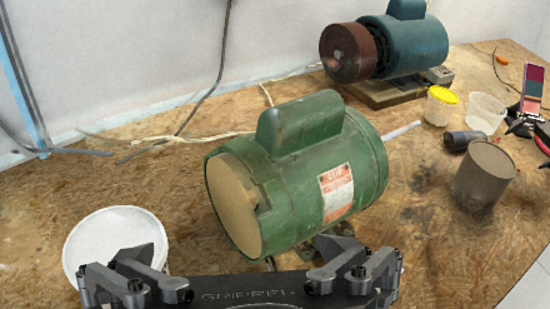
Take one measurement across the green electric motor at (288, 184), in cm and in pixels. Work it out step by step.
Physical size ~ 26.1 cm
Opposite edges: (221, 226), (377, 131)
Size in pixels = sqrt((377 - 221)**2 + (226 - 131)**2) = 183 px
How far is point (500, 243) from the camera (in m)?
0.520
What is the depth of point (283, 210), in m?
0.413
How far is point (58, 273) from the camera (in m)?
0.516
